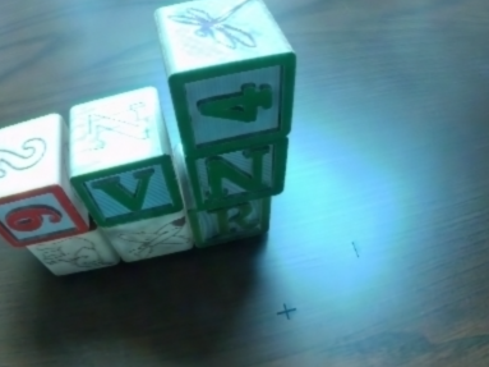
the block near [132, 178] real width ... 3.0 cm
